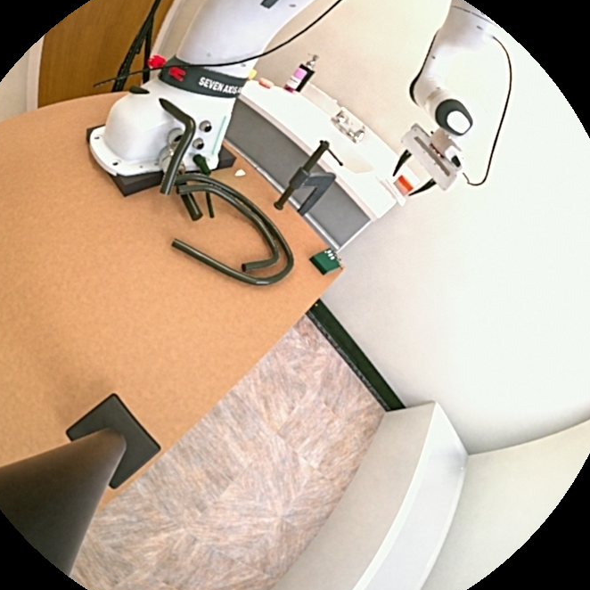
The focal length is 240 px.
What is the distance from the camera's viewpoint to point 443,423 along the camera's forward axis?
3.665 feet

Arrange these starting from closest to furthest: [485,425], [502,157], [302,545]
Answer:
1. [502,157]
2. [302,545]
3. [485,425]

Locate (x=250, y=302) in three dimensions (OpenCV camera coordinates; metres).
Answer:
(-0.050, 0.009, 0.269)

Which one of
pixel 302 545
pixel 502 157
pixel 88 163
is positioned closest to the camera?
pixel 88 163

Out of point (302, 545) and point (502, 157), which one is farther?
point (302, 545)

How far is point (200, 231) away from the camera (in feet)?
0.895

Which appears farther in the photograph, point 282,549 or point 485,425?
point 485,425

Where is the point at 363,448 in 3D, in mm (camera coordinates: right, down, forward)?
(419, 903, 1190)

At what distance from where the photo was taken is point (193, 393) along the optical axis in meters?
0.189

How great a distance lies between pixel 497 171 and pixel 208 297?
975 millimetres

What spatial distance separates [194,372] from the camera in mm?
199

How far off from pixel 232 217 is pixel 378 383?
137.5 cm

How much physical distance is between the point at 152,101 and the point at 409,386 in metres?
1.552

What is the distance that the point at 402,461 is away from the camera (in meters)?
0.950

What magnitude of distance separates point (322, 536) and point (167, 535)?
73.4 cm

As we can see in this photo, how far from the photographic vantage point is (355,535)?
26.77 inches

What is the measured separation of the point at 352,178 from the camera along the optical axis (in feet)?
1.583

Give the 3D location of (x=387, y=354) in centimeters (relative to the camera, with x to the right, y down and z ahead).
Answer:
(50.7, 32.1, 122.8)

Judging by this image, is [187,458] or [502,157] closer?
[502,157]

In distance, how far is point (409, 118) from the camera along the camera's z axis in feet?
2.109

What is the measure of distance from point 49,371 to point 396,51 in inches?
46.59

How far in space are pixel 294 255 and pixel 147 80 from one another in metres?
1.181

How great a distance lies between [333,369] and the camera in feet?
4.382
